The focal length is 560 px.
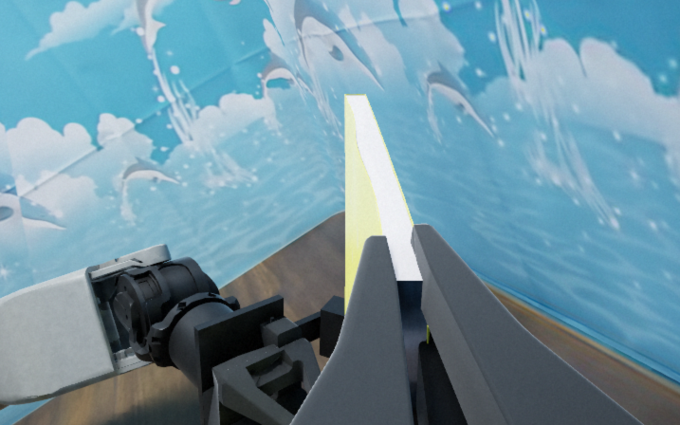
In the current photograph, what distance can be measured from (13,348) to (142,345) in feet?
0.353

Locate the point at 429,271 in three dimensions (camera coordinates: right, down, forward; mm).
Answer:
(13, 8, 79)

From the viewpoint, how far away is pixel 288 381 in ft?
1.190

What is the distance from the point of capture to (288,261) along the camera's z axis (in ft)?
2.534

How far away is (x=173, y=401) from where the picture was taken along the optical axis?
0.595 m

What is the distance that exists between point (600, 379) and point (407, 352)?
331 mm

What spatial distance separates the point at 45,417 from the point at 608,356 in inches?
26.25

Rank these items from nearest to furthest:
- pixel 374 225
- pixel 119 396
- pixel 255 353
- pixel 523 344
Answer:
pixel 523 344 < pixel 374 225 < pixel 255 353 < pixel 119 396

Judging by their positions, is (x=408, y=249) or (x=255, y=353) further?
(x=255, y=353)

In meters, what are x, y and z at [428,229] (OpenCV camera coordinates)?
(0.014, 0.003, 0.091)

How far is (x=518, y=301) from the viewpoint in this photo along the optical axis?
0.473 meters

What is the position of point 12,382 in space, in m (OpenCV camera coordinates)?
(-0.265, 0.138, 0.450)

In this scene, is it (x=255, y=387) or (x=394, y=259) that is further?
(x=255, y=387)

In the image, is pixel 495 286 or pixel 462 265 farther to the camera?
pixel 495 286

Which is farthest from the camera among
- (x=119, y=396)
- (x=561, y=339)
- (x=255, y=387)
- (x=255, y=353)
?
(x=119, y=396)

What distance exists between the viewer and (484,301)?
7.0 centimetres

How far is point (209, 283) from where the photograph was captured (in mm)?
476

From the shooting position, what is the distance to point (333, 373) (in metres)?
0.060

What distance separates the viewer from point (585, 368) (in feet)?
1.249

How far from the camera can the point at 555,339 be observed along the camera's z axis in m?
0.416

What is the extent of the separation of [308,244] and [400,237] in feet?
2.280

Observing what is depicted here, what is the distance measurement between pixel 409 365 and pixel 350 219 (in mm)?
136

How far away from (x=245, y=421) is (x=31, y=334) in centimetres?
20.8
